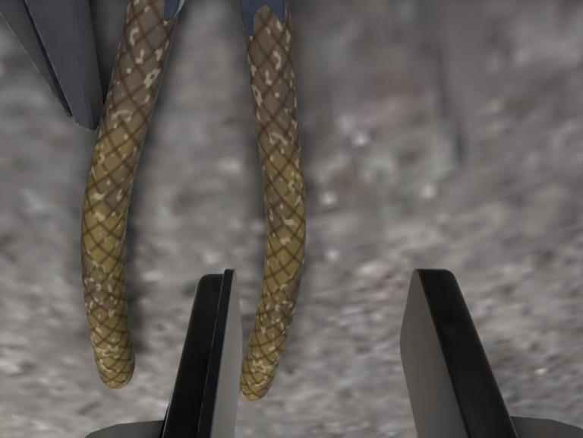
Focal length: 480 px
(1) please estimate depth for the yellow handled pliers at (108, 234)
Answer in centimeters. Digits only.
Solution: 11
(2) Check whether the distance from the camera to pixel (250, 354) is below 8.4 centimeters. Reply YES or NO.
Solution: NO.
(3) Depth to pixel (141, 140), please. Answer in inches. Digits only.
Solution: 4
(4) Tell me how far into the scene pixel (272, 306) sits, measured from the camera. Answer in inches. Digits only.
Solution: 5
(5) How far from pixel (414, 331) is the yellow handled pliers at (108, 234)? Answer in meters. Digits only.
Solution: 0.07
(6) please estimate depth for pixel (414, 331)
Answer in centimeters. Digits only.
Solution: 8
